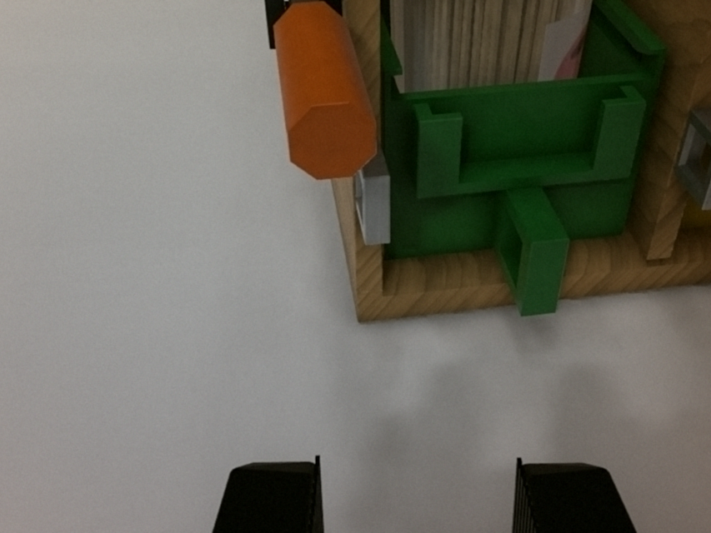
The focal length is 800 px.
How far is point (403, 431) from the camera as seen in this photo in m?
0.17

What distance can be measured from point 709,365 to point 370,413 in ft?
0.25

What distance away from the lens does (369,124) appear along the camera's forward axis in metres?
0.11

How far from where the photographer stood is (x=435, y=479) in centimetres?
15.7

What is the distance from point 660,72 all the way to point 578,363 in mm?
66

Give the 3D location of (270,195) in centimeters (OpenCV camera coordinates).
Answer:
(-2.5, -2.1, 23.2)

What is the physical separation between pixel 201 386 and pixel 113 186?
0.09 metres

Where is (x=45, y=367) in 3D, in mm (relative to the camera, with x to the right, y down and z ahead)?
(-70, 23, 183)

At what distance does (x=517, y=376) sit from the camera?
17.7 cm

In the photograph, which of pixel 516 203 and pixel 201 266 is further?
pixel 201 266

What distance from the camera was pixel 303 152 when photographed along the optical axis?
0.356 feet

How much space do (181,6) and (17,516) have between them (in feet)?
0.80

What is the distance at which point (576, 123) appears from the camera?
17.3 centimetres

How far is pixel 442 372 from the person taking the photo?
7.02 inches

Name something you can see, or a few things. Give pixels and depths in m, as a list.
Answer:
- orange-handled rod (327,97): 0.105 m

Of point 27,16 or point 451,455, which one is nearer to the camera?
point 451,455

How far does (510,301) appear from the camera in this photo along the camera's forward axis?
0.630 ft

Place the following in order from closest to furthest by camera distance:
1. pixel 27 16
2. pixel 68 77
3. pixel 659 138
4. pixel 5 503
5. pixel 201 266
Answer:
pixel 5 503 < pixel 659 138 < pixel 201 266 < pixel 68 77 < pixel 27 16
